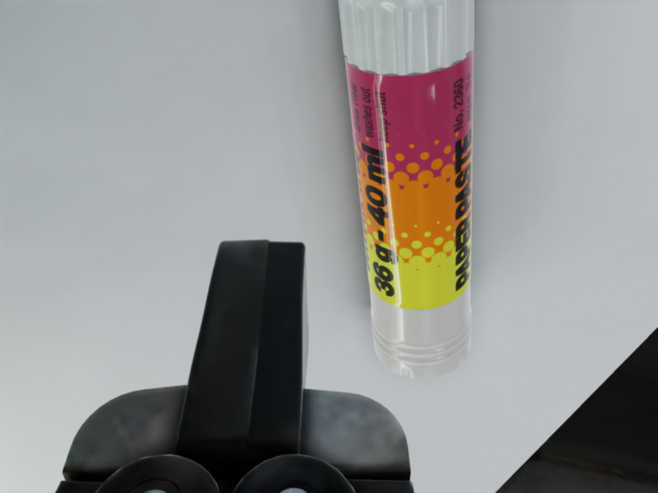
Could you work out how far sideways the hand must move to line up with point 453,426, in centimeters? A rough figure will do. 6 cm to the right.
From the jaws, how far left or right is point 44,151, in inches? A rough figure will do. 3 in to the left.
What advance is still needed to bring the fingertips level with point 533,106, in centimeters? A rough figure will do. ~9 cm.
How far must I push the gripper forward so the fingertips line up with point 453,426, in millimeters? ~92 mm.
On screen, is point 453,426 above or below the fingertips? Below.
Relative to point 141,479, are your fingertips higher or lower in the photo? Higher.
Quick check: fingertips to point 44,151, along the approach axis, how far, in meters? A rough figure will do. ~0.09 m.
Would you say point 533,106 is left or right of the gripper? Right.
